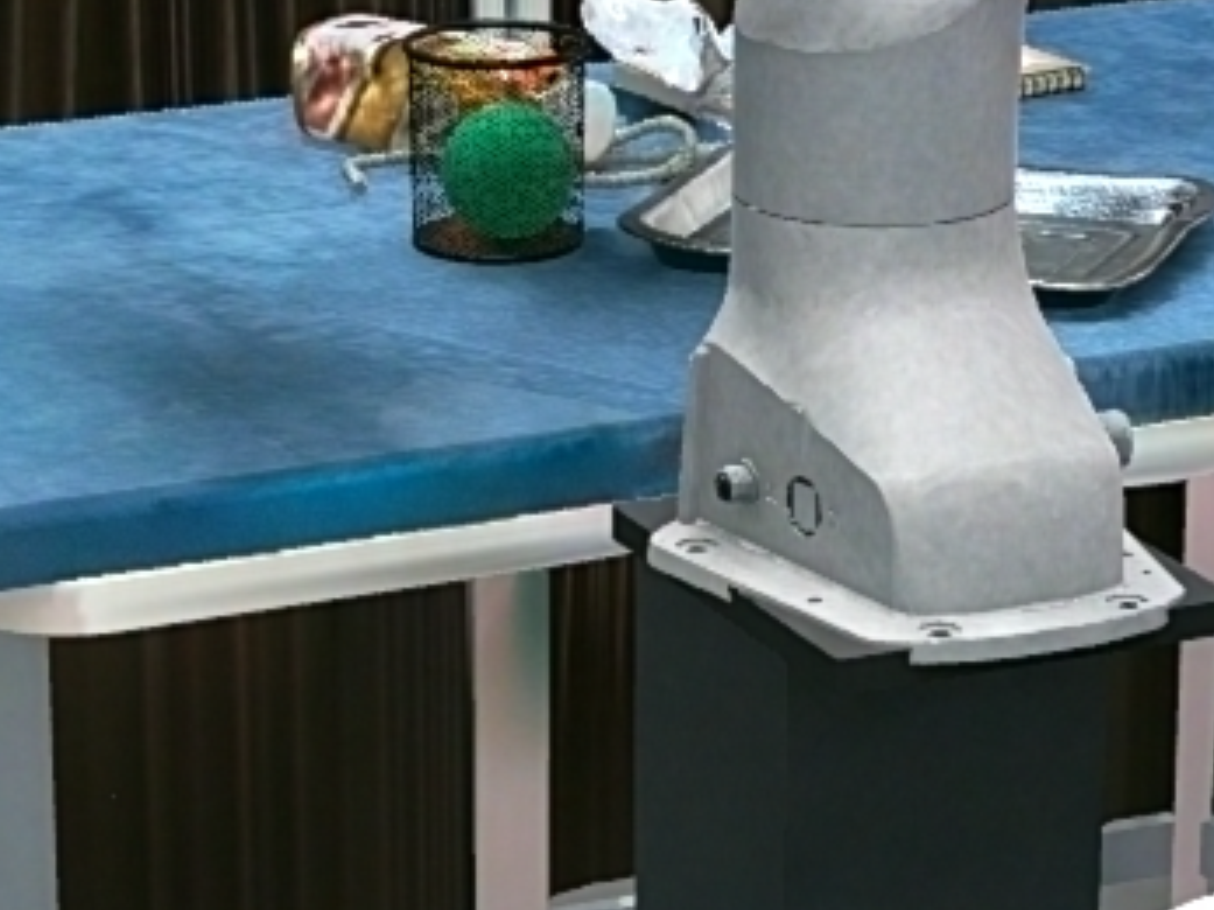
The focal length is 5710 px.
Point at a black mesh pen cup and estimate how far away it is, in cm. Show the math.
Position in the image: (446, 246)
Endpoints: (410, 141), (584, 141)
Apparent span = 584 − 410 = 174 px
Real span ≈ 8.1 cm
Depth = focal length × real span ÷ apparent span = 5710 × 8.1 ÷ 174 = 265.8 cm
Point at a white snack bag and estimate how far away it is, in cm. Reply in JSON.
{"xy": [687, 47], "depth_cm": 288.1}
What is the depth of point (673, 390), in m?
2.467
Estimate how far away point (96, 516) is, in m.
2.329
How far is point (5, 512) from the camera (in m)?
2.316
